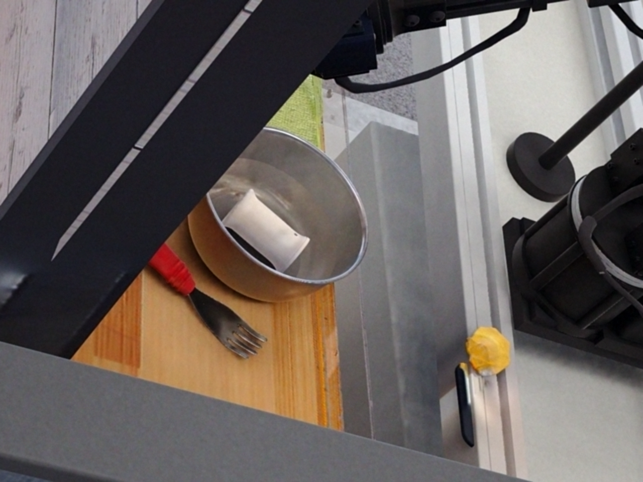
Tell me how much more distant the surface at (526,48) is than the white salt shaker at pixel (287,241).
0.37 meters
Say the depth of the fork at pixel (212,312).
1.17 meters
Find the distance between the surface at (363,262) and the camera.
1.63 meters
